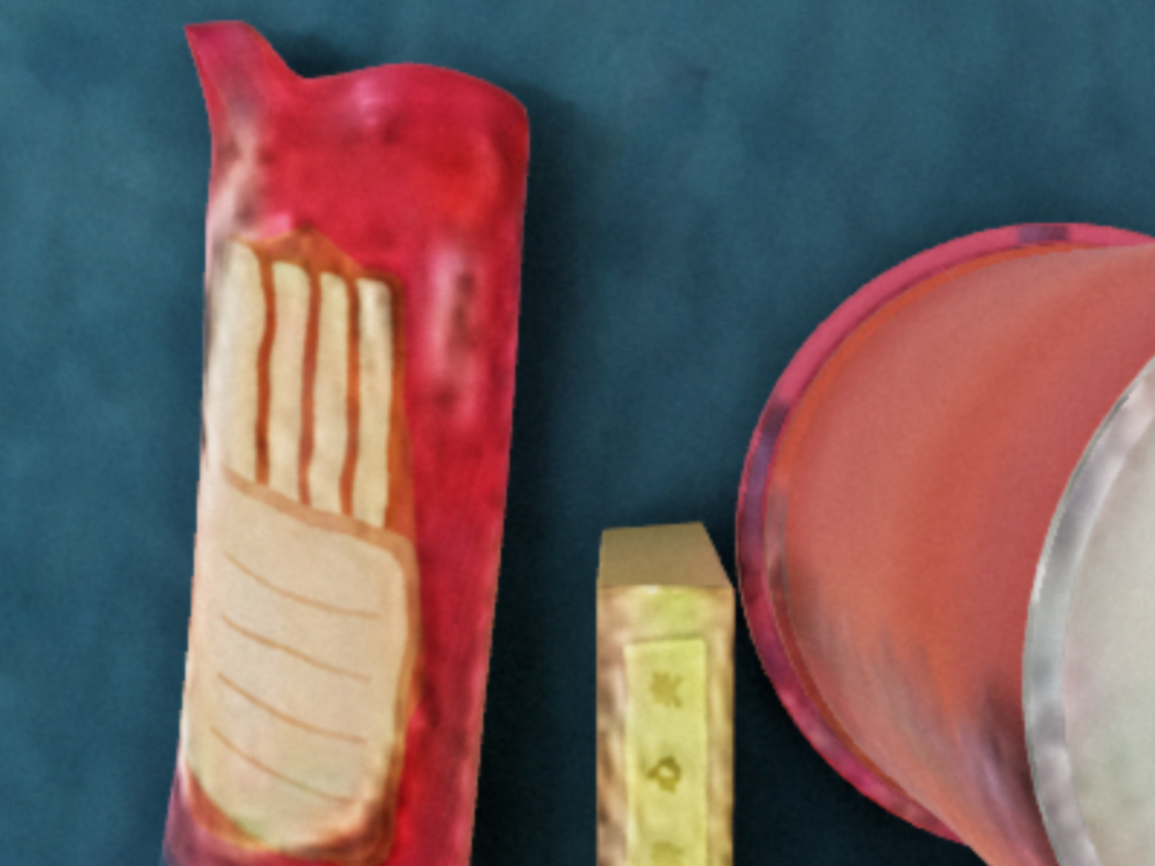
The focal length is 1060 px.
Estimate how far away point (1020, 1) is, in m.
0.208
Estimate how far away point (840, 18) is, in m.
0.208
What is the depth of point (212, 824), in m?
0.171
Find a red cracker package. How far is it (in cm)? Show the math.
Pixel: (316, 204)
Edges: (188, 639), (488, 650)
Size in the image = √((488 − 188)² + (650 − 639)²) = 300 px
True size ≈ 5.2 cm
Distance = focal length × true size ÷ size in the image = 1060 × 5.2 ÷ 300 = 18.4 cm
